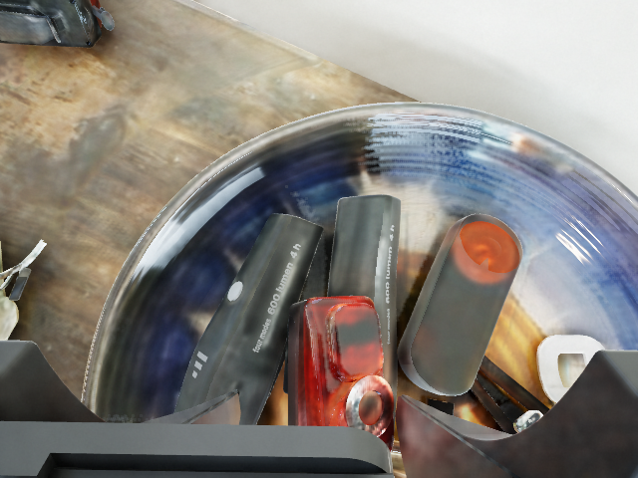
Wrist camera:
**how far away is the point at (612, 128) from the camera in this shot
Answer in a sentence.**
The point at (612, 128) lies at roughly 0.210 meters from the camera.

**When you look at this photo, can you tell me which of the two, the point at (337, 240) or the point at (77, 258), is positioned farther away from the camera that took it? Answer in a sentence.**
Checking the point at (337, 240) against the point at (77, 258), the farther from the camera turns out to be the point at (77, 258).

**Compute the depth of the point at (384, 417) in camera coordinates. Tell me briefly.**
The point at (384, 417) sits 0.148 meters from the camera.

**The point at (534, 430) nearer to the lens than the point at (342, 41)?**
yep

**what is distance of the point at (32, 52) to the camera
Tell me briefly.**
The point at (32, 52) is at a depth of 0.257 meters.

